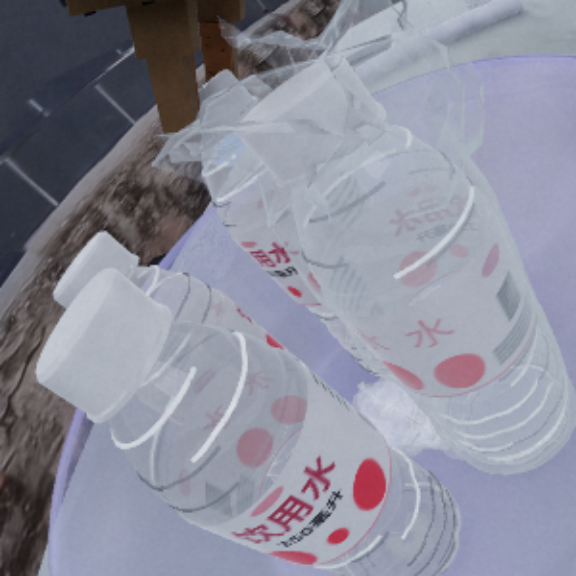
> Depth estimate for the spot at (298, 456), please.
11 cm
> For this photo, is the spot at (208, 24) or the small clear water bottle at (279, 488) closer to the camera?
The small clear water bottle at (279, 488)
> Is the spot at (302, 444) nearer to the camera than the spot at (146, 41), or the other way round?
The spot at (302, 444)
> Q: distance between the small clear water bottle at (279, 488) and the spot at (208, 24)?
17 cm
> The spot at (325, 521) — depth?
12 cm
